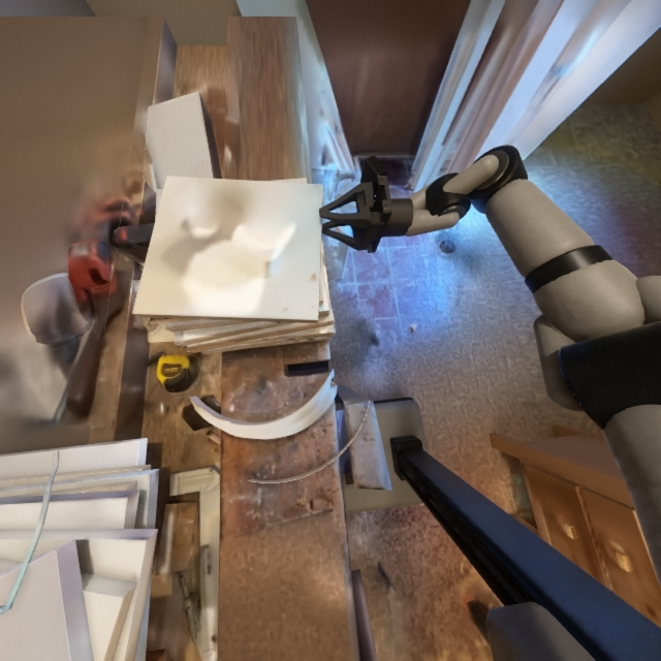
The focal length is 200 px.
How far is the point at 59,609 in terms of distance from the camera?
0.21 metres

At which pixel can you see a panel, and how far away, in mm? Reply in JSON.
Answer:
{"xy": [226, 258], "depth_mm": 305}

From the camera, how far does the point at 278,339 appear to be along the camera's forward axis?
1.266 ft

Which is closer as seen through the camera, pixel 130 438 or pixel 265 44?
pixel 130 438

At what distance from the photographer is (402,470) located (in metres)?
0.89

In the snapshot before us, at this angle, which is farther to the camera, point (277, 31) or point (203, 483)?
point (277, 31)

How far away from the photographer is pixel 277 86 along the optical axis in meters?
0.59

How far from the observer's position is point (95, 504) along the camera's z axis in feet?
0.92

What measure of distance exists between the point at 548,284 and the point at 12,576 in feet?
2.17

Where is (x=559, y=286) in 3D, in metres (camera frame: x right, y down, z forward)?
(0.239, -0.046, 0.210)

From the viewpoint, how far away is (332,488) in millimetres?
377

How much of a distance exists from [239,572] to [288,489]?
0.15 meters

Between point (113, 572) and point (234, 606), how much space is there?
21.1 centimetres

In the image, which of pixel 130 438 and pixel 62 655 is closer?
pixel 62 655

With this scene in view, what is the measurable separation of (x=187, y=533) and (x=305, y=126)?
101.0 cm

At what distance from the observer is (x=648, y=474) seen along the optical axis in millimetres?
132

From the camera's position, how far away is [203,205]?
32.4 centimetres

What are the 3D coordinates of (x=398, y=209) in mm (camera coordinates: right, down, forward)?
(105, -188, 311)
